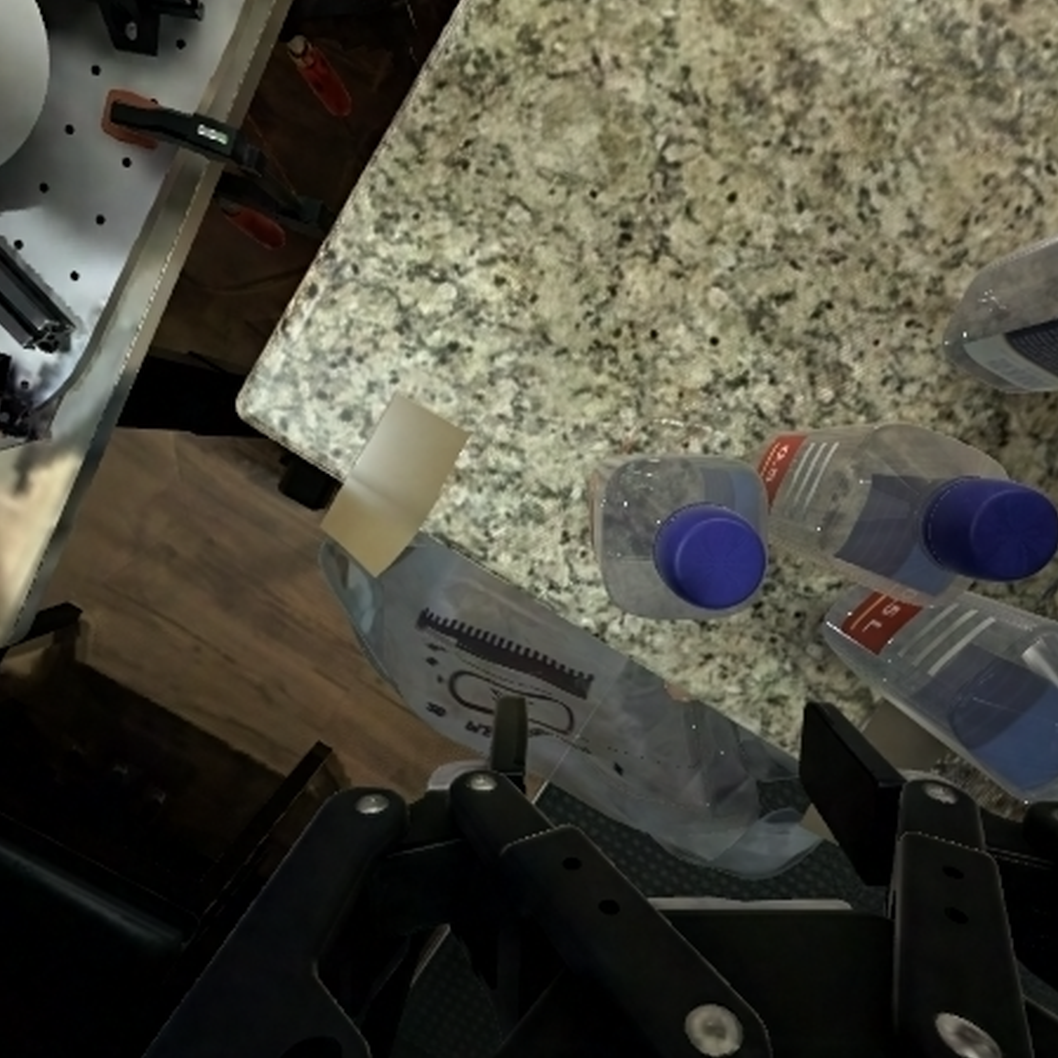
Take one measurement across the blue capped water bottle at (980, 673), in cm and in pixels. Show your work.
Physical span: about 6.4 cm
Opposite edges: (934, 735), (1028, 612)
Span in pixels = sqrt((1028 - 934)^2 + (735 - 612)^2) = 155 px
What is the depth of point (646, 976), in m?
0.068
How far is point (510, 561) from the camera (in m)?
0.366
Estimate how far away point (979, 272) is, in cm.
34.4
